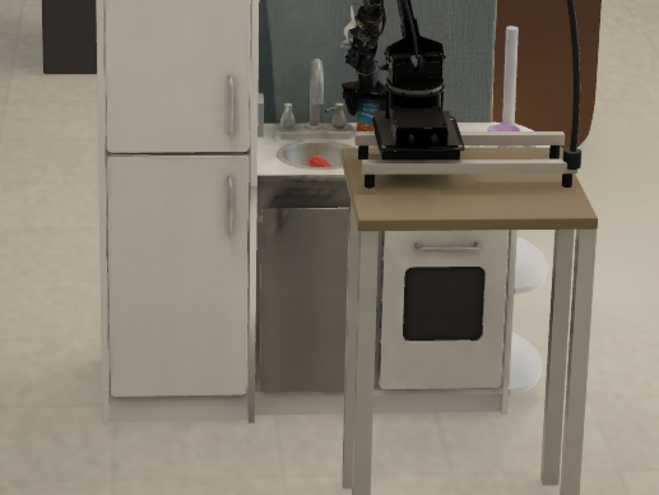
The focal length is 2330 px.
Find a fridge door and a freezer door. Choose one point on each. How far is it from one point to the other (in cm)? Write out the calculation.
Fridge door: at (170, 296), depth ≈ 435.5 cm
Freezer door: at (182, 59), depth ≈ 419.5 cm
Gap in the image plane ≈ 43.6 cm
Depth gap = 435.5 - 419.5 = 16.0 cm
Straight-line distance = √(gap in the image plane² + depth gap²) = √(43.6² + 16.0²) = 46.4 cm
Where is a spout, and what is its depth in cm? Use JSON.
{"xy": [314, 83], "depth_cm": 439.8}
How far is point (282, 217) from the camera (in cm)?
432.4
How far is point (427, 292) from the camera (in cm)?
440.8
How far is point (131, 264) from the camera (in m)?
4.326
